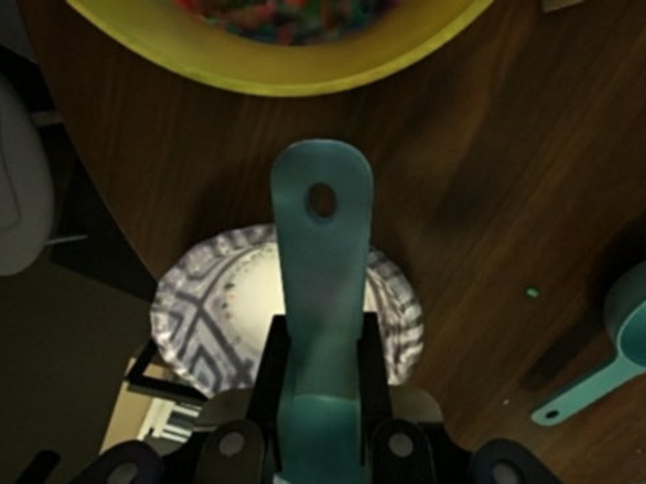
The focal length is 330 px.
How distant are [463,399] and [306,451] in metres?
0.174

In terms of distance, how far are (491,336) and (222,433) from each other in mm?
221

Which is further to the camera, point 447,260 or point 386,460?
point 447,260

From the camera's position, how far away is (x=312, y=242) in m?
0.082

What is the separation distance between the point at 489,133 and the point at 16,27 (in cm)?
105.9

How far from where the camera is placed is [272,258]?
0.686ft

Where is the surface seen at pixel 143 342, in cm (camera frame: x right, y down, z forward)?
(-85.9, 48.1, 165.2)

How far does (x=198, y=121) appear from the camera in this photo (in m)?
0.176

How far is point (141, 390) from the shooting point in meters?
0.496

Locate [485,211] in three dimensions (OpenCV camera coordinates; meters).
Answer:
(0.097, -0.018, 0.195)

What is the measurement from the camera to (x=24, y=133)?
0.823 meters

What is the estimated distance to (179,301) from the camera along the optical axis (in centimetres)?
18.5

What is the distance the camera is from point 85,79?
0.555 ft

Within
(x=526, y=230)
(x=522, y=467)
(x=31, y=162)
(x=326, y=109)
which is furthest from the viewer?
(x=31, y=162)

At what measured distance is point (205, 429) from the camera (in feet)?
0.253

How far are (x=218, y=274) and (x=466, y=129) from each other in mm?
162

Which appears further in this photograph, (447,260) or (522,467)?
(447,260)
